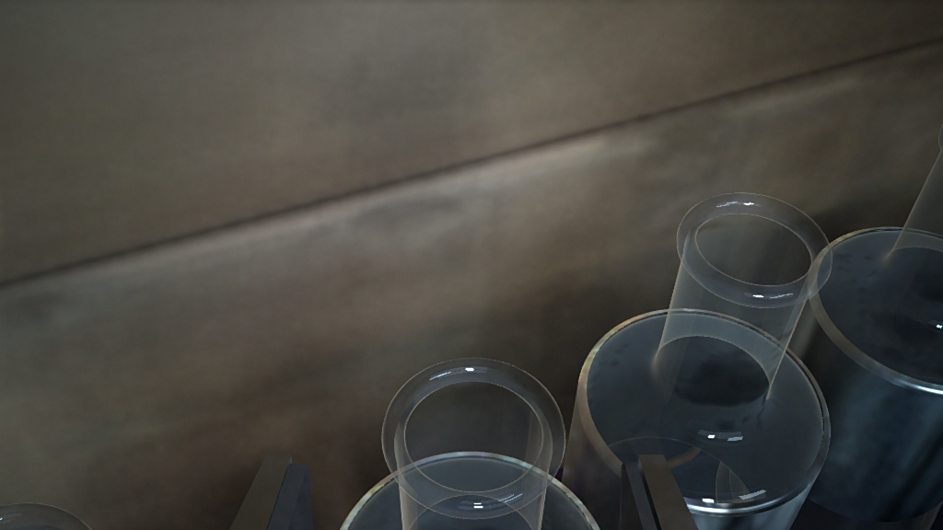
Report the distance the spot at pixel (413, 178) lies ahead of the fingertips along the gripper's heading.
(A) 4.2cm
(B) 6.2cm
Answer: (B)
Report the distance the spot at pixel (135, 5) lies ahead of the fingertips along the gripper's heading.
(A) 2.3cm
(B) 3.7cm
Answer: (A)
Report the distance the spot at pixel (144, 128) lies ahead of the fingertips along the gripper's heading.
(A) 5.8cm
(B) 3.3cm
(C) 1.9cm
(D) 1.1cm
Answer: (B)
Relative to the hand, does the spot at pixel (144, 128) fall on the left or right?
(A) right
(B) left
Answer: (B)
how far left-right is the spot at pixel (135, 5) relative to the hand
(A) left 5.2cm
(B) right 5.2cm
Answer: (A)
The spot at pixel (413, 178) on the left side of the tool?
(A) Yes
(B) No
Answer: (A)
